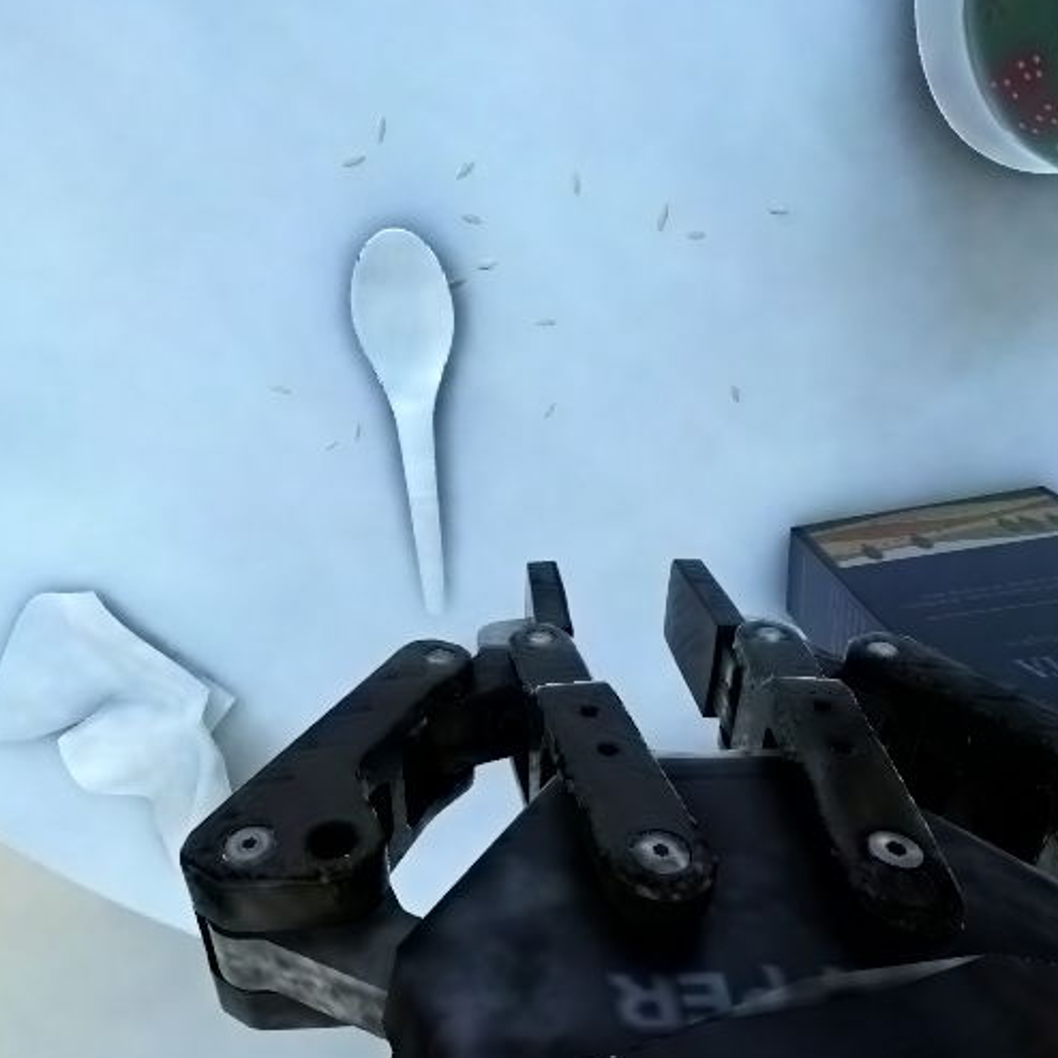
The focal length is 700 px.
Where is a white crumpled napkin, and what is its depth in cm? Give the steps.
Pixel: (97, 658)
Edges: (75, 780), (160, 652)
Size in the image = √((160 - 75)² + (780 - 652)²) = 154 px
Real size ≈ 6.8 cm
Distance = focal length × real size / size in the image = 700 × 6.8 / 154 = 30.9 cm
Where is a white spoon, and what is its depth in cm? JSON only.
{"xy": [412, 283], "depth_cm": 23.6}
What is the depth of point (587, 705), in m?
0.100
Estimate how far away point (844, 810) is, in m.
0.082
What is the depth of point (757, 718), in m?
0.112
